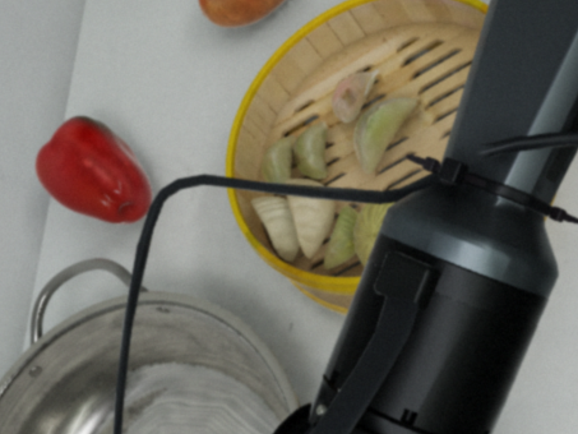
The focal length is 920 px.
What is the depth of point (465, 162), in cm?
27.4
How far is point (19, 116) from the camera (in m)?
0.778
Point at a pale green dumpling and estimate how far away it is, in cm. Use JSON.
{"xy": [368, 133], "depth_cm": 60.8}
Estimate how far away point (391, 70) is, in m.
0.648
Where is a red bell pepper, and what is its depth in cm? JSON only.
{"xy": [68, 165], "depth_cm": 69.1}
